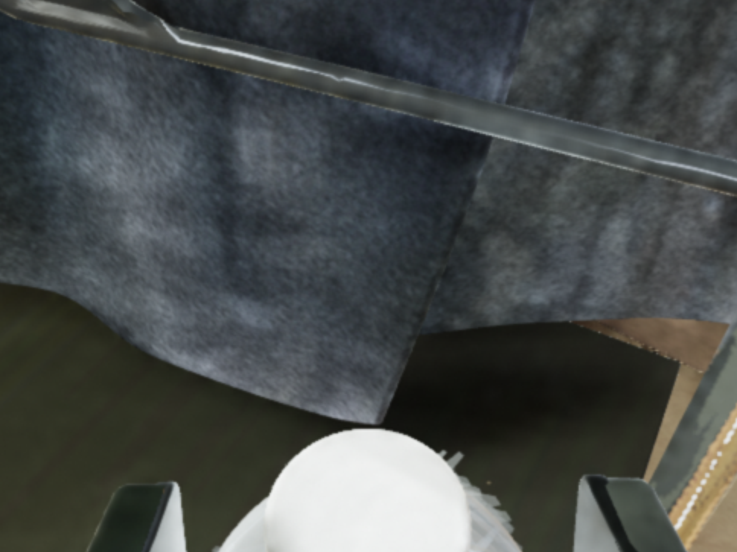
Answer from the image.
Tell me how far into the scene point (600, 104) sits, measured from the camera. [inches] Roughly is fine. 11 inches.
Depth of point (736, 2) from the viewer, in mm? 254 millimeters.
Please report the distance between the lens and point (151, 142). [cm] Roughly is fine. 25 centimeters.
